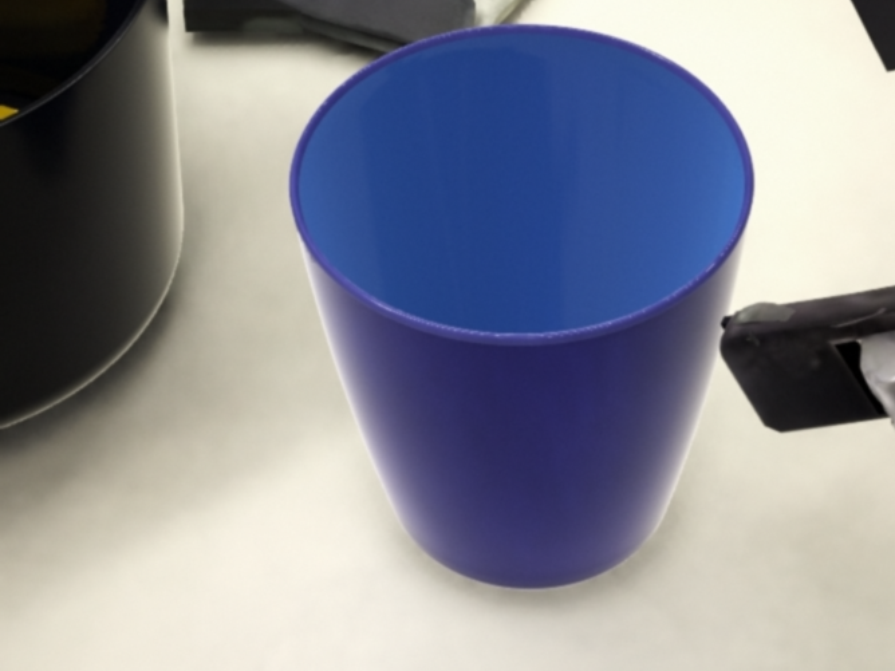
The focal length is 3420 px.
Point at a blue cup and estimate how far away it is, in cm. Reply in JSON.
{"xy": [487, 348], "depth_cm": 54.5}
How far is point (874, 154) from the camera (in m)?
0.691
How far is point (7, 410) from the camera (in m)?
0.629
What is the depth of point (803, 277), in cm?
66.6
